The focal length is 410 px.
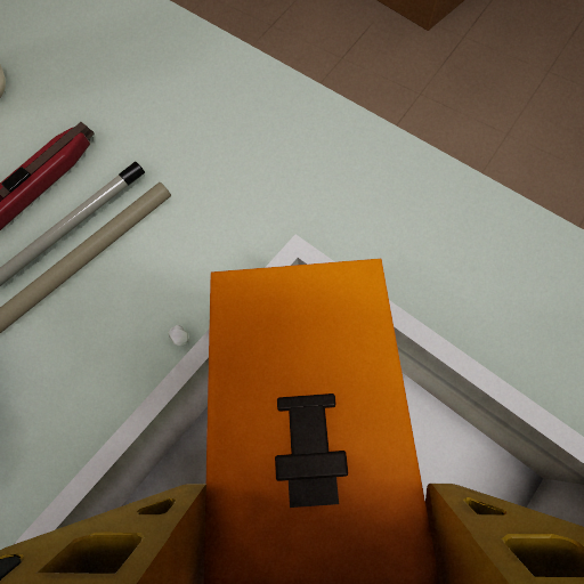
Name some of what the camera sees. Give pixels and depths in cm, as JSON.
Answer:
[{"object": "red utility knife", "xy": [38, 165], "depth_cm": 26.1}, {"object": "orange case", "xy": [306, 423], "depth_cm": 8.9}, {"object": "beige-brown stick", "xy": [118, 227], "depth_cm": 24.6}, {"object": "light grey pen", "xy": [113, 185], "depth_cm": 25.7}]

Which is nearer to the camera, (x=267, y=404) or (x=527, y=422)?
(x=267, y=404)

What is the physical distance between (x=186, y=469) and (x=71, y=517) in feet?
0.184

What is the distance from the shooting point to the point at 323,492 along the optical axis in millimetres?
84

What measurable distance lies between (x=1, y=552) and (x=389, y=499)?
67 millimetres

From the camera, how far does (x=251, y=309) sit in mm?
102

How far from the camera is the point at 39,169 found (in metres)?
0.261

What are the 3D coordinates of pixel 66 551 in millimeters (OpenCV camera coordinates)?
(-35, 40, 63)

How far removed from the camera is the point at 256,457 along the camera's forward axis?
8.7 cm

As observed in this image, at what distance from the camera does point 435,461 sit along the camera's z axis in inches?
7.62

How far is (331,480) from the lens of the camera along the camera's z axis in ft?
0.277

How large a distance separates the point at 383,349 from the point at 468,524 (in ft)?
0.126

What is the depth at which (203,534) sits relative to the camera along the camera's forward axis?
0.084m

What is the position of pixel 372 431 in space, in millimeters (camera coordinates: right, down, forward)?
(17, 30, 89)

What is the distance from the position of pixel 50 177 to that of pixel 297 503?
0.267m

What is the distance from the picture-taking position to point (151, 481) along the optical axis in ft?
0.647

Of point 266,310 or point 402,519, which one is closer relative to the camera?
point 402,519

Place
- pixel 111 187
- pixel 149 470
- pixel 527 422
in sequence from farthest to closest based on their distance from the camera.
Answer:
pixel 111 187
pixel 149 470
pixel 527 422
